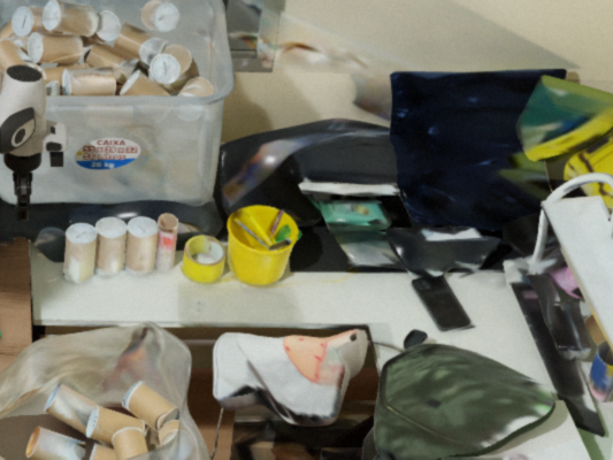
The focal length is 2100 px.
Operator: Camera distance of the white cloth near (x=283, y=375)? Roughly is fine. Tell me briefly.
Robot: Estimated at 4.3 m.
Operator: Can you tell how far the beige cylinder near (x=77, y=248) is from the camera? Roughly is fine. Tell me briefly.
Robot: Approximately 4.4 m.
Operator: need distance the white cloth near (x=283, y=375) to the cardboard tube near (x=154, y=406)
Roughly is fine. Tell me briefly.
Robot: Best guess: 0.3 m.
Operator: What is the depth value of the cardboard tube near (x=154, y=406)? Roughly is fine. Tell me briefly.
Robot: Roughly 4.1 m from the viewpoint.
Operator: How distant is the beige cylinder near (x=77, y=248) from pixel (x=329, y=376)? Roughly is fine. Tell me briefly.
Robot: About 0.6 m apart.
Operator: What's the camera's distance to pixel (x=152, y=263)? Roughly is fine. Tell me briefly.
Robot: Roughly 4.5 m.
